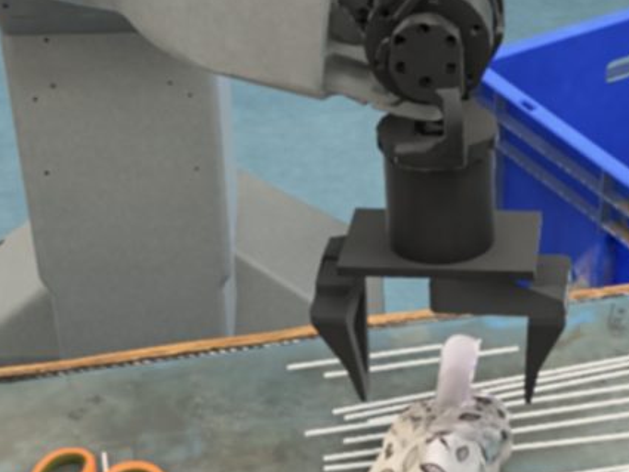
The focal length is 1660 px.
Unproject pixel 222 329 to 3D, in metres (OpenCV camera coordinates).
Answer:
(-0.089, 0.091, 1.626)

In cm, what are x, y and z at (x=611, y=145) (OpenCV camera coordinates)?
(34.4, -10.5, 190.7)

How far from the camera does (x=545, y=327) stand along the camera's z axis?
33.56 inches

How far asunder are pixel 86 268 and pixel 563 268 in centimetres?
78.4

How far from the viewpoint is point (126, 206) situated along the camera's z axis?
5.068 ft

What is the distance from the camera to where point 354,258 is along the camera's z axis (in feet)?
2.83

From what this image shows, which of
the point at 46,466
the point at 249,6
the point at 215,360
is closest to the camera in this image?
the point at 249,6

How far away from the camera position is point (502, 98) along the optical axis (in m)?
1.71

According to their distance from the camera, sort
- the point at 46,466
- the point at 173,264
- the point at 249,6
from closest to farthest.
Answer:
the point at 249,6 → the point at 46,466 → the point at 173,264

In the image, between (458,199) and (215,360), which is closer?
(458,199)

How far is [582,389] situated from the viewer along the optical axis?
3.309ft

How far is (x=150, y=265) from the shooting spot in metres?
1.58

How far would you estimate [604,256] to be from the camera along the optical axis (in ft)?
5.35

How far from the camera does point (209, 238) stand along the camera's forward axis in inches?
61.60

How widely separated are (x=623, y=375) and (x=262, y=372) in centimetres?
22.5

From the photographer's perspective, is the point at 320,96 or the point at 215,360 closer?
the point at 320,96

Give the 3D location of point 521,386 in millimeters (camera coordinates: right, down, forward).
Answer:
(127, 93, 1013)

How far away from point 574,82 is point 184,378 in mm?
914

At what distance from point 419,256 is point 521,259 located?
53 mm

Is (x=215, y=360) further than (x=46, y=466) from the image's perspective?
Yes

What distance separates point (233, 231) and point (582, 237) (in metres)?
0.35

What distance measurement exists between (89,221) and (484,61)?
0.82 m

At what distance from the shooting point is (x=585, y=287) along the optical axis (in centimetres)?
168.9
